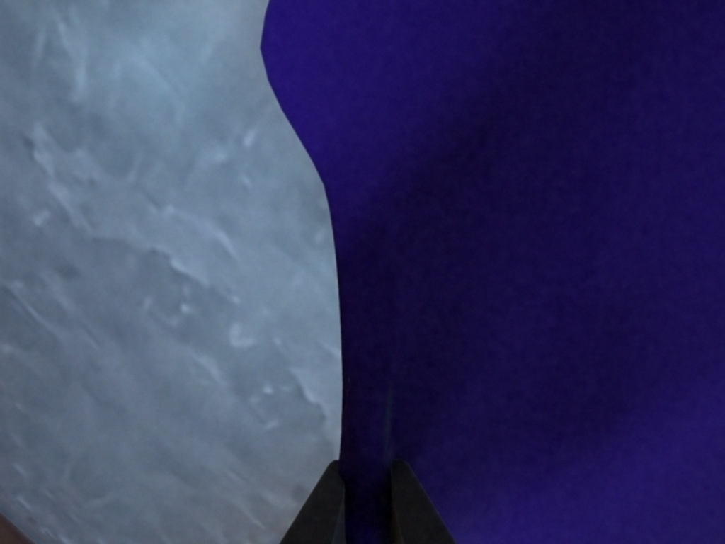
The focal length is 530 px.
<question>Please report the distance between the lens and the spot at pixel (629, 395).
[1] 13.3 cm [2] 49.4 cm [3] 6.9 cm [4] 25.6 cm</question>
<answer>1</answer>
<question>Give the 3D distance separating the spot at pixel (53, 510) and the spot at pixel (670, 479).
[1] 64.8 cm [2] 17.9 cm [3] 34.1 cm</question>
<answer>3</answer>
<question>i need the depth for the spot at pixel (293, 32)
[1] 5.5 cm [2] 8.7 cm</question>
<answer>2</answer>
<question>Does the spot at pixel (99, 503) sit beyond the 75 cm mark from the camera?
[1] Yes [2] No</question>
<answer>2</answer>
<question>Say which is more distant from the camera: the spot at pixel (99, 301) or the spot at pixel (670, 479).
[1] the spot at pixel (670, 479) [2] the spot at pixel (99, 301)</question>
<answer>2</answer>
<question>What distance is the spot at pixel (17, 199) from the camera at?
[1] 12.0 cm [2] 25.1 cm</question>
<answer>2</answer>
